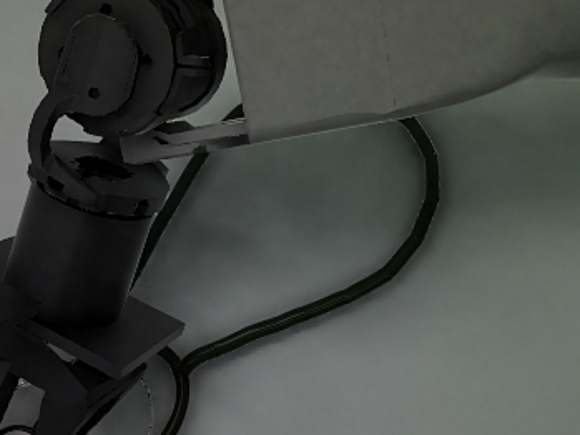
Let me know the depth of the long black tube at (218, 346). Give it in mm. Leave out the unit.
520
Which of the two, the surface at (72, 279) or the surface at (552, 229), is further from the camera?
surface at (552, 229)
From the long black tube at (218, 346), how far is the surface at (417, 234), in mm? Leave out the unit.
122
In this image, which is closer: the surface at (83, 410) or the surface at (417, 234)?
surface at (83, 410)
Less than 1000 millimeters from the camera: is that where the surface at (378, 261) is?
Yes
Please report the distance between the lens and the surface at (29, 37). Give it in mm. Leave out the unit.
616
How far away does the surface at (87, 410) sit from the point where this was shot, in mm? Leave out the unit.
433
